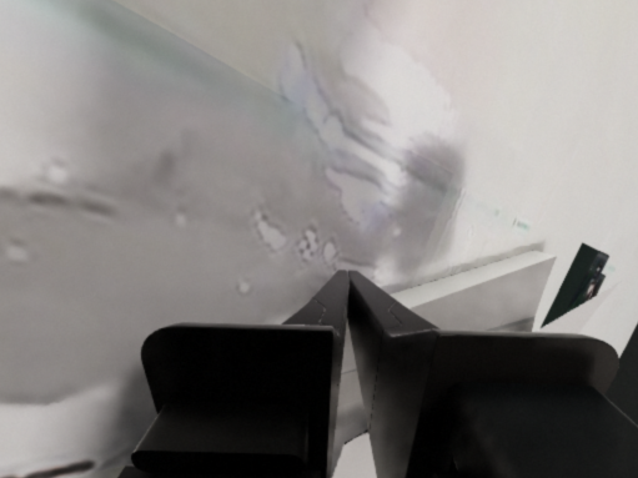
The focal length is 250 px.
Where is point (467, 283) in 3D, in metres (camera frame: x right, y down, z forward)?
(0.092, 0.027, 0.146)

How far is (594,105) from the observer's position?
0.179m

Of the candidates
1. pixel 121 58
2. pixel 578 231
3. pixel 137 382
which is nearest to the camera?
pixel 121 58

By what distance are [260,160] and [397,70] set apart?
71 mm

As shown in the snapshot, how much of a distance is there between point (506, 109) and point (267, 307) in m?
0.170

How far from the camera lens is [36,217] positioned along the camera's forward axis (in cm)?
7.0

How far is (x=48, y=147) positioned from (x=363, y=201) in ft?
0.335

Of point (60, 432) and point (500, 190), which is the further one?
point (500, 190)

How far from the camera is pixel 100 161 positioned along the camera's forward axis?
7.3 centimetres

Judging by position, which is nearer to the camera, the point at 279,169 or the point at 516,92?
the point at 279,169

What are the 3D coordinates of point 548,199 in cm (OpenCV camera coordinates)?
(18.3, -3.2, 18.7)

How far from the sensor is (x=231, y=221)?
0.091m

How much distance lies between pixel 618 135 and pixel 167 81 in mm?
349

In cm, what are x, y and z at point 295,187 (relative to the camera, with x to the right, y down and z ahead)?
(-0.9, -2.0, 9.8)

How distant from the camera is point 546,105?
15.3 centimetres

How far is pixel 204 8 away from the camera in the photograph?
0.073 m

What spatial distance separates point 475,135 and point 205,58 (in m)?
0.134

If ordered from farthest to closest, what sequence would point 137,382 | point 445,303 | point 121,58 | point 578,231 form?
point 578,231, point 445,303, point 137,382, point 121,58

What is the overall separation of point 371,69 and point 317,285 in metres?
0.094

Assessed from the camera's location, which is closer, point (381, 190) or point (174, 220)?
point (174, 220)

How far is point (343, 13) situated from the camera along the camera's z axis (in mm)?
88

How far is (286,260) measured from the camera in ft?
0.344

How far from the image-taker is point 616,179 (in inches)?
9.24
